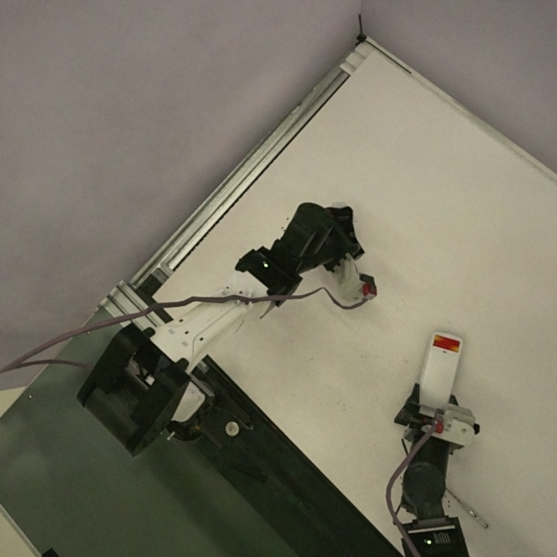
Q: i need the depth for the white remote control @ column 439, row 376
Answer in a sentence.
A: It's 778 mm away.
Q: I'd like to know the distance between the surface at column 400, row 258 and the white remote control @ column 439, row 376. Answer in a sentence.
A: It's about 233 mm.
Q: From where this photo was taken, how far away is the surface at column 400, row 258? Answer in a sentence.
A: The depth is 865 mm.
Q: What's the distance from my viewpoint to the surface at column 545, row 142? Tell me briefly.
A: 810 mm from the camera.
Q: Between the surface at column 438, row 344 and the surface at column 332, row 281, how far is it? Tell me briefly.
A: Best guess: 230 mm.
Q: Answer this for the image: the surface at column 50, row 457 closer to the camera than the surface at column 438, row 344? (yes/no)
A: no
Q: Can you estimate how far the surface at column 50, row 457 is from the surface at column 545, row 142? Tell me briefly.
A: approx 1158 mm
